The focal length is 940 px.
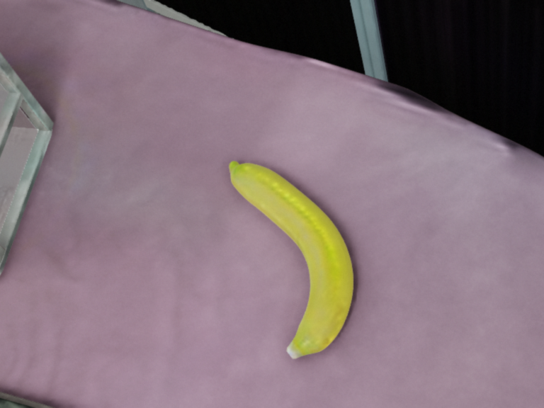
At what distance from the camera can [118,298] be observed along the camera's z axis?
79.0cm

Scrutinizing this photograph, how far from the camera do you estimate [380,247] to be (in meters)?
0.762

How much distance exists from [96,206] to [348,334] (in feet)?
0.846

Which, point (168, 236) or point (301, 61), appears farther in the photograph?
point (301, 61)

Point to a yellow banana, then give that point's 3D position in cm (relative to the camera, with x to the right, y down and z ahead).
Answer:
(304, 216), at (2.6, 1.0, 75.4)

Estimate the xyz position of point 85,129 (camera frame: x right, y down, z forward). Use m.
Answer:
(-0.172, -0.068, 0.878)

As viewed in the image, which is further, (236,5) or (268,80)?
(236,5)

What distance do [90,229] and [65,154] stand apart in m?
0.086

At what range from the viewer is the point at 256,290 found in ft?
2.518

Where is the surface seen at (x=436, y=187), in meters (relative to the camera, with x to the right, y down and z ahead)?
(0.136, -0.014, 0.776)

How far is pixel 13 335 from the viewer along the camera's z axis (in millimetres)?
795

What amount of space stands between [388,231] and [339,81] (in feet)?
0.516

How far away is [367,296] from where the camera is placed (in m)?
0.745

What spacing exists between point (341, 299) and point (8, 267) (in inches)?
11.86

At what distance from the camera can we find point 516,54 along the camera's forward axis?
1.021 m

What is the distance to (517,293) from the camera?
0.720m

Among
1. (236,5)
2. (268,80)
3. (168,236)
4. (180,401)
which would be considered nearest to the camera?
(180,401)

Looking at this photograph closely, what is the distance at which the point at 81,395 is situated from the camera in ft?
2.485
